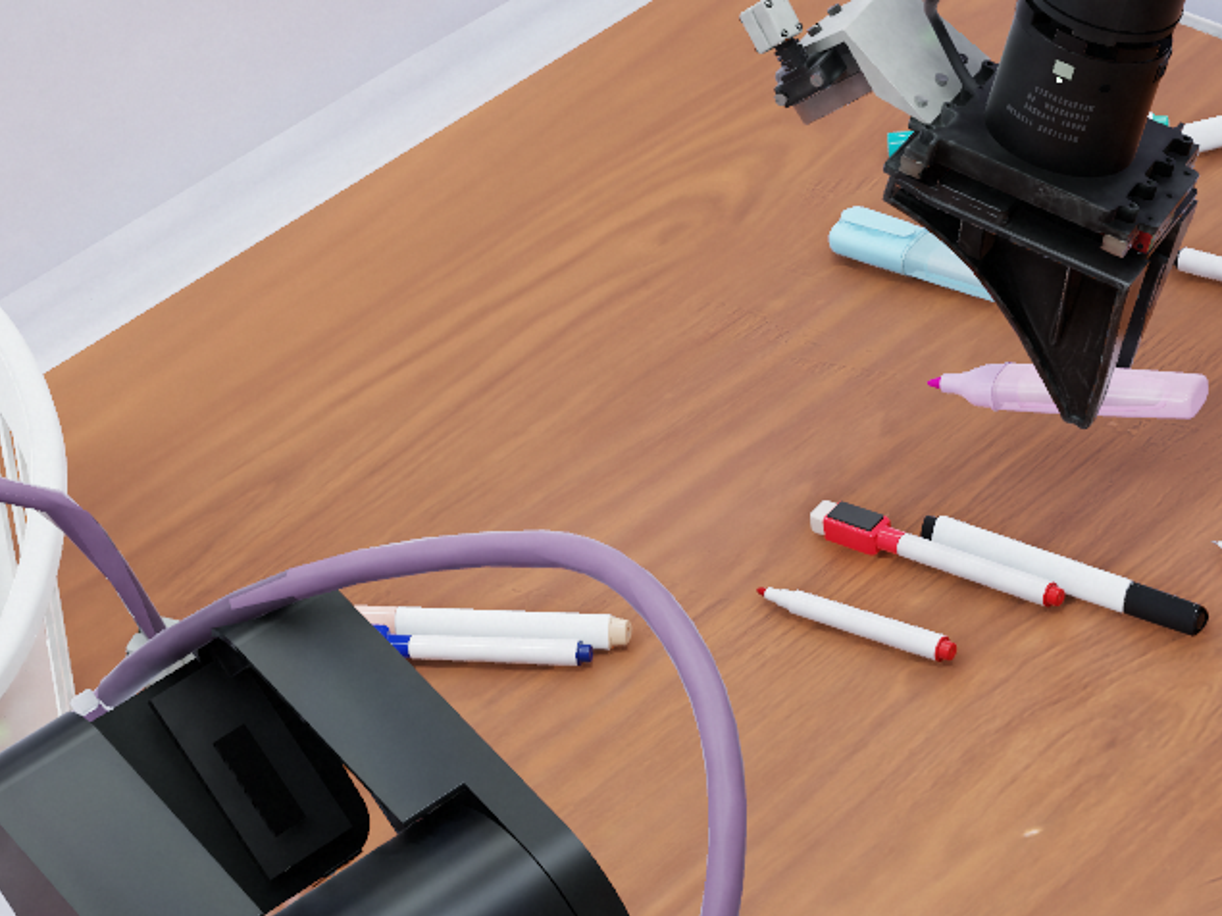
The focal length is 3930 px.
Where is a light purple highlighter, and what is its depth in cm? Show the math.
Position in the image: (1144, 403)
Opposite edges: (1108, 391), (1206, 398)
Size in pixels = √((1206 − 1108)² + (398 − 391)²) = 98 px
Actual size ≈ 3.6 cm
Distance from the camera = focal length × actual size / size in pixels = 3930 × 3.6 / 98 = 144.4 cm
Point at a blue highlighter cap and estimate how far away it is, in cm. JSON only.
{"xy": [882, 239], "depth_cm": 166.5}
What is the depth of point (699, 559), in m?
1.539
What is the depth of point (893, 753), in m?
1.432
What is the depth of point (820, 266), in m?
1.684
